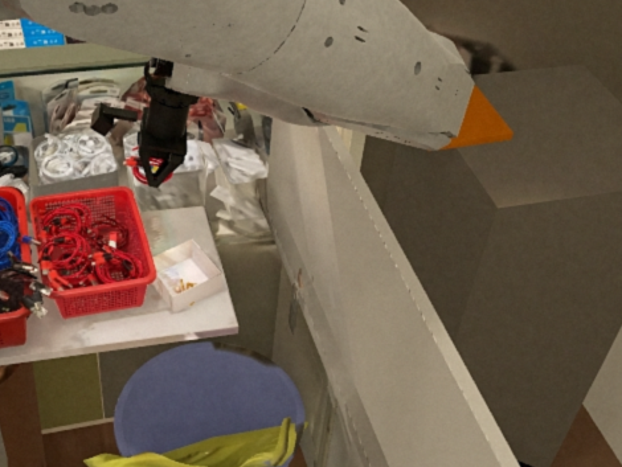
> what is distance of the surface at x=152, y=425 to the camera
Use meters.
1.72 m
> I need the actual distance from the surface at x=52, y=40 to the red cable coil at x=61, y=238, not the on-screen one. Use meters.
0.35 m
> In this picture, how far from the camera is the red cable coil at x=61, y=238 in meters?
1.25 m
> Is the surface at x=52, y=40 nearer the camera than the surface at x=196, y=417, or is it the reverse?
the surface at x=52, y=40
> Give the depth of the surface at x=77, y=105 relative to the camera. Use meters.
1.57 m
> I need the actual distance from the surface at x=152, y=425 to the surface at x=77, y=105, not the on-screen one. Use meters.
0.64 m
